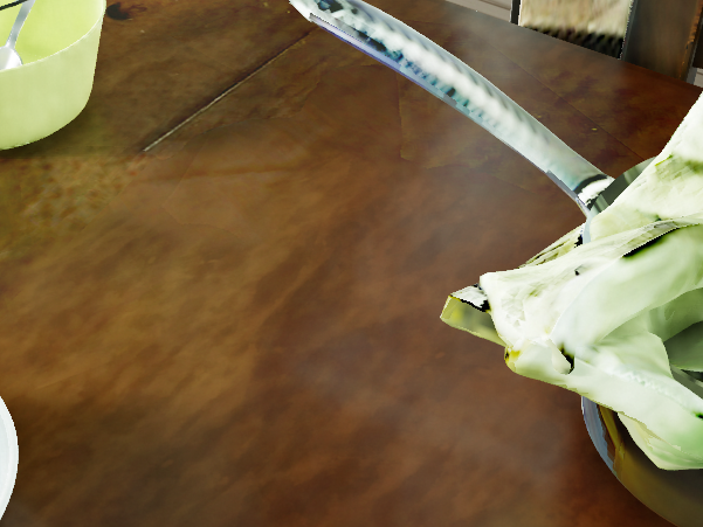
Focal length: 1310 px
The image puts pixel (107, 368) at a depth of 20.2 inches.
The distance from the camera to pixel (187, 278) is 21.9 inches.
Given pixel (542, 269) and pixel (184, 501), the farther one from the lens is pixel (184, 501).
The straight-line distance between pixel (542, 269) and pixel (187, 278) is 7.9 inches.
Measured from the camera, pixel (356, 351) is 20.6 inches away.
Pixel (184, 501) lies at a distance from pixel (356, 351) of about 3.9 inches.
